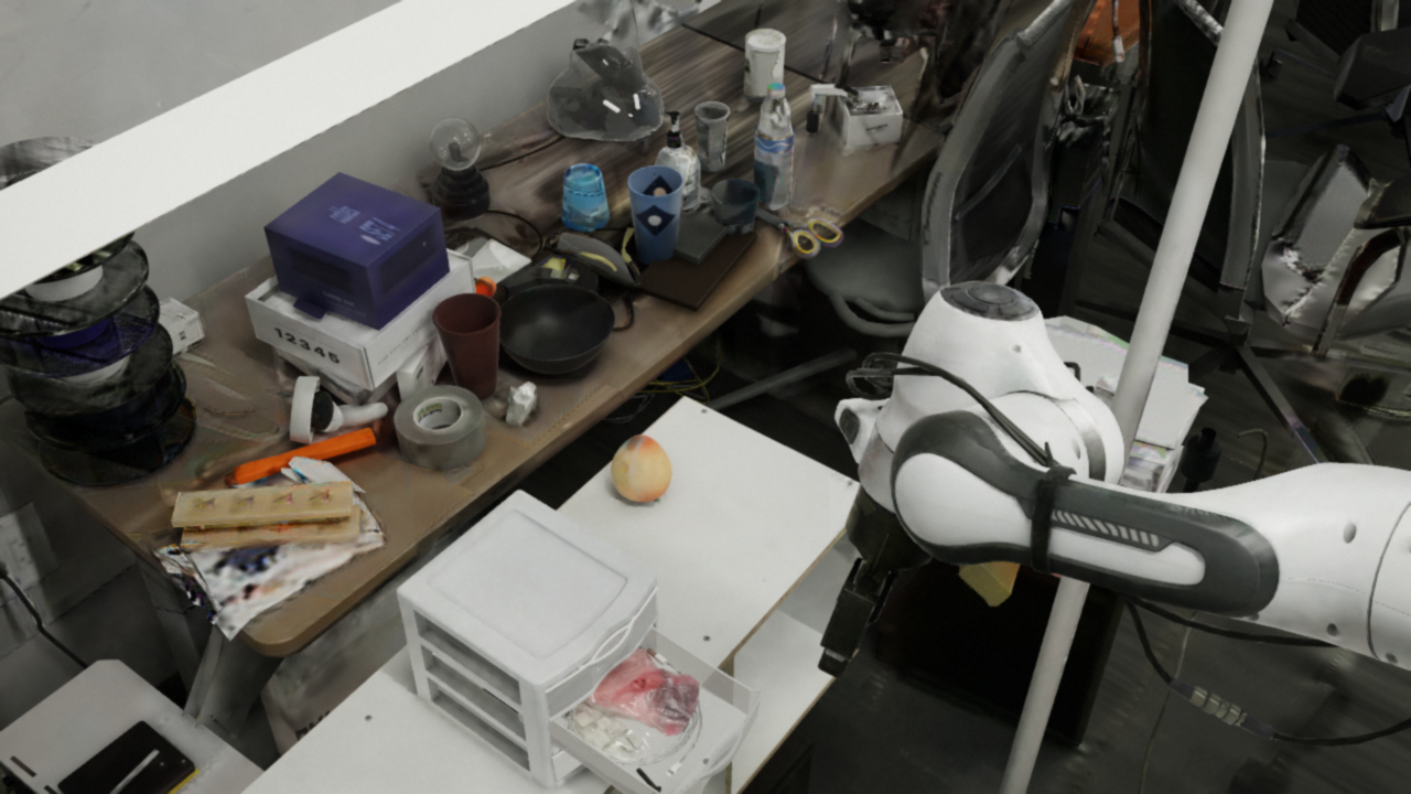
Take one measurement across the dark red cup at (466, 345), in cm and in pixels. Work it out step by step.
True span ≈ 7.7 cm
Edges: (442, 344), (499, 347)
Span in pixels = √((499 − 442)² + (347 − 344)²) = 57 px
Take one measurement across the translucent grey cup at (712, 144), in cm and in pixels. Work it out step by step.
True span ≈ 11.5 cm
Edges: (712, 101), (712, 171)
Span in pixels = 171 − 101 = 70 px
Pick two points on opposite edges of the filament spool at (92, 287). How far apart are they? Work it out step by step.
True span ≈ 18.3 cm
Edges: (9, 330), (147, 259)
Span in pixels = √((147 − 9)² + (330 − 259)²) = 155 px
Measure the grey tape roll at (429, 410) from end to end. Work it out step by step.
True span ≈ 11.6 cm
Edges: (397, 436), (484, 418)
Span in pixels = √((484 − 397)² + (436 − 418)²) = 89 px
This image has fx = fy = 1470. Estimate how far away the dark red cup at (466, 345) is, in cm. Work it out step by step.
Distance = focal length × true span ÷ span in pixels = 1470 × 7.7 ÷ 57 = 198.6 cm
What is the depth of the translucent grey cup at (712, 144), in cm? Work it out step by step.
Distance = focal length × true span ÷ span in pixels = 1470 × 11.5 ÷ 70 = 241.5 cm
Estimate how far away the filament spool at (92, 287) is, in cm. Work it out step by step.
Distance = focal length × true span ÷ span in pixels = 1470 × 18.3 ÷ 155 = 173.6 cm
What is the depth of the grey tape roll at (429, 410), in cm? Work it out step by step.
Distance = focal length × true span ÷ span in pixels = 1470 × 11.6 ÷ 89 = 191.6 cm
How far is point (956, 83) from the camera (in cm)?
264.0
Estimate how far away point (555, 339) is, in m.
2.13
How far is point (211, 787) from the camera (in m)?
1.97
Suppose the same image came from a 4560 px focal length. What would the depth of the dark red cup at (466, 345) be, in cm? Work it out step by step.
Distance = focal length × true span ÷ span in pixels = 4560 × 7.7 ÷ 57 = 616.0 cm
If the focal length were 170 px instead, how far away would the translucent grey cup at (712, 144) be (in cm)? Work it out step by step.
Distance = focal length × true span ÷ span in pixels = 170 × 11.5 ÷ 70 = 27.9 cm
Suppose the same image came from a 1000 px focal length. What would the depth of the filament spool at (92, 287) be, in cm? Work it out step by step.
Distance = focal length × true span ÷ span in pixels = 1000 × 18.3 ÷ 155 = 118.1 cm
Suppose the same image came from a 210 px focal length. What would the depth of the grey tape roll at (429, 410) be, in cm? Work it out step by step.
Distance = focal length × true span ÷ span in pixels = 210 × 11.6 ÷ 89 = 27.4 cm
